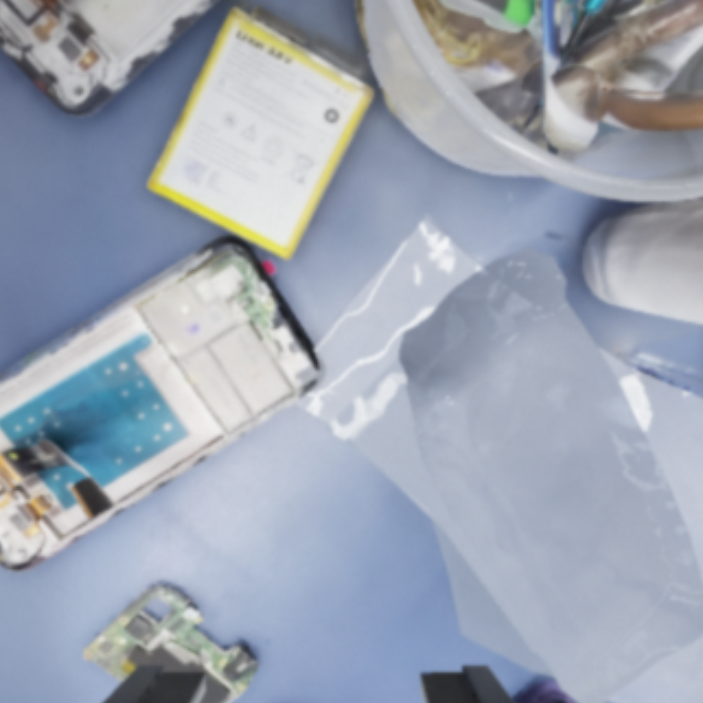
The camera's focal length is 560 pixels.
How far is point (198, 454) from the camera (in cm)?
22.7
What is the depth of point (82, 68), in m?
0.199
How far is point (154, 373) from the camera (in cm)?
22.3
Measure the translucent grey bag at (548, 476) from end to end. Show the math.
True size ~ 17.9 cm
Edges: (451, 289), (648, 667)
Size in the image = sqrt((648 - 451)**2 + (667 - 289)**2) = 426 px
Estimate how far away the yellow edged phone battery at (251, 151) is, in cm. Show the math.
True size ~ 7.2 cm
Edges: (216, 223), (304, 48)
Size in the image = sqrt((304 - 216)**2 + (223 - 48)**2) = 196 px
Depth = focal length * true size / size in the image = 560 * 7.2 / 196 = 20.6 cm
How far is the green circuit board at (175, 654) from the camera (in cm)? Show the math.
True size ~ 6.5 cm
Edges: (119, 615), (236, 697)
Size in the image = sqrt((236 - 119)**2 + (697 - 615)**2) = 143 px
Depth = focal length * true size / size in the image = 560 * 6.5 / 143 = 25.5 cm
